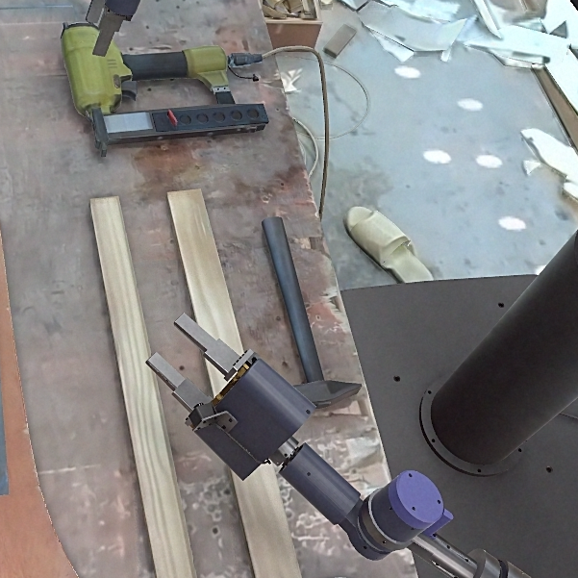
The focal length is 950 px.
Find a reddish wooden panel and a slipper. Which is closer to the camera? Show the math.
Reddish wooden panel: pixel (27, 573), depth ≈ 111.8 cm
Slipper: pixel (382, 242), depth ≈ 230.3 cm
Comparison: 111.8 < 230.3
Closer: reddish wooden panel
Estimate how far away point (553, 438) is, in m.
1.693
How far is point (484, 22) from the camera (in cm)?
285.7
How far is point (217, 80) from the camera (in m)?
1.555
